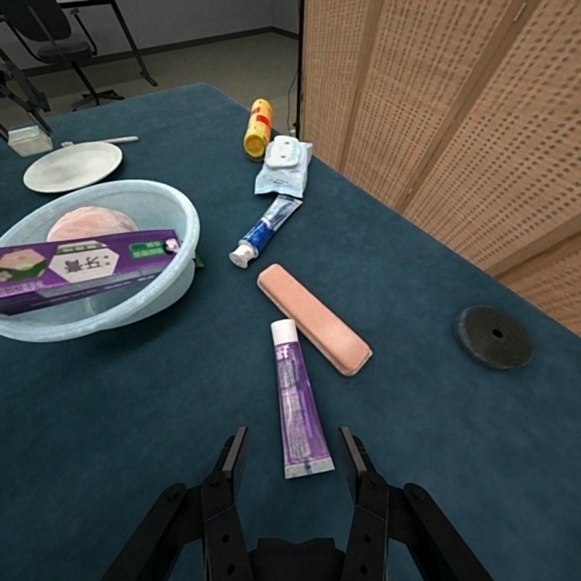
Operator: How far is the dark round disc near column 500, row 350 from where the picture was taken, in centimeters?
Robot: 23.8 cm.
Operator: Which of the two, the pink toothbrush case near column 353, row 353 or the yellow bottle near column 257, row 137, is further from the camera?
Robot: The yellow bottle.
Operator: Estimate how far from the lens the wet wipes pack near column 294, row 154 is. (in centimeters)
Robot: 39.0 cm.
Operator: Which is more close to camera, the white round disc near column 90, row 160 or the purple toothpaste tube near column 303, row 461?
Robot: The purple toothpaste tube.
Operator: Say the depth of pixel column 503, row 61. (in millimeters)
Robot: 476 mm.
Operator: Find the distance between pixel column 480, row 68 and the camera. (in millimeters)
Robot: 522 mm.
